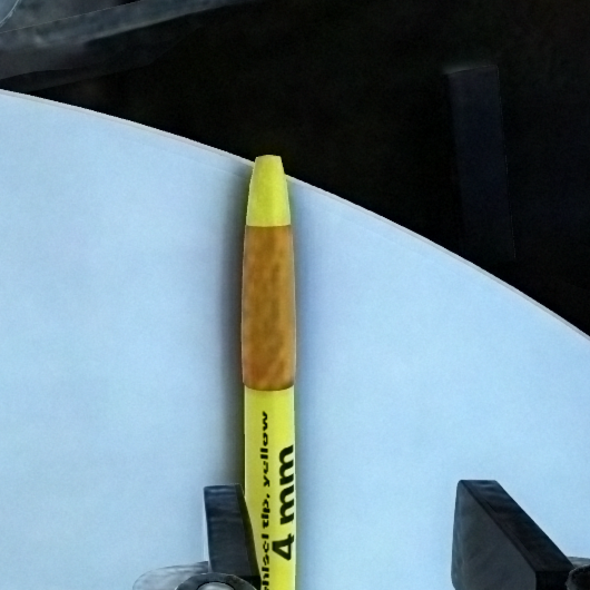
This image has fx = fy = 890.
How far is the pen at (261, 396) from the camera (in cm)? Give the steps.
True span ≈ 1.1 cm
Edges: (244, 396), (293, 396)
Span in the image = 293 - 244 = 49 px
Depth = focal length × true span / span in the image = 890 × 1.1 / 49 = 20.0 cm
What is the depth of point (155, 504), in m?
0.213
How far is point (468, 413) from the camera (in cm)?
20.9
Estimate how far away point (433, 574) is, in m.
0.218
